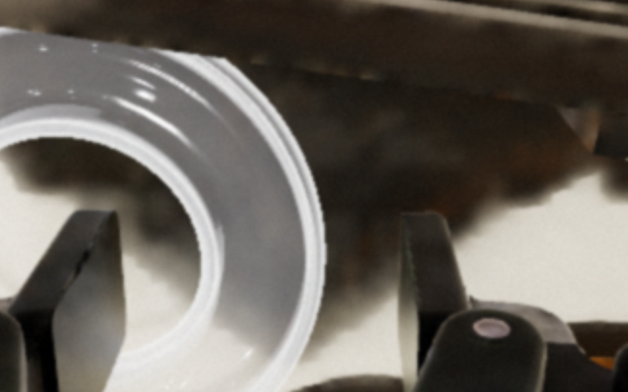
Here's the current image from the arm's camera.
Hey, which is nearer the camera, the spot at pixel (x=337, y=219) or the spot at pixel (x=105, y=342)? Answer in a sentence.
=> Of the spot at pixel (x=337, y=219) and the spot at pixel (x=105, y=342), nearest the camera position is the spot at pixel (x=105, y=342).
Please compute the straight-line distance between the spot at pixel (x=617, y=168) and the spot at pixel (x=474, y=221). Report lengths in inches. Answer in a sentence.
=> The spot at pixel (x=474, y=221) lies at a distance from the spot at pixel (x=617, y=168) of about 1.0in.
What depth does the camera see the spot at pixel (x=617, y=168) at? Report lengths in inches. Answer in a sentence.
=> The spot at pixel (x=617, y=168) is at a depth of 6.7in.
Distance of the spot at pixel (x=105, y=342) relative to the spot at pixel (x=364, y=190)? Report lengths in inches. Answer in a sentence.
=> The vector from the spot at pixel (x=364, y=190) to the spot at pixel (x=105, y=342) has a length of 2.1in.
Could you figure out which of the spot at pixel (x=28, y=282) and the spot at pixel (x=474, y=221) is farther away? Answer in a sentence.
=> Of the spot at pixel (x=28, y=282) and the spot at pixel (x=474, y=221), the one farther from the camera is the spot at pixel (x=474, y=221).
What's the depth to the spot at pixel (x=350, y=180)? Report lengths in inches. Answer in a sentence.
=> The range from the camera to the spot at pixel (x=350, y=180) is 6.8in.
What's the depth of the spot at pixel (x=364, y=190) in this frame? Report lengths in inches. Answer in a sentence.
=> Judging by eye, the spot at pixel (x=364, y=190) is 6.8in from the camera.
